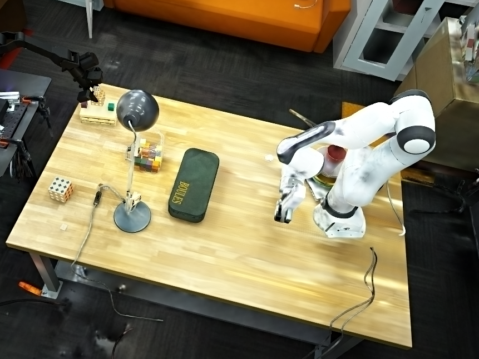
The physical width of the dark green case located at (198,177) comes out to 0.16 meters.
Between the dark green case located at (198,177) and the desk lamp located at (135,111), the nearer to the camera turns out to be the desk lamp.
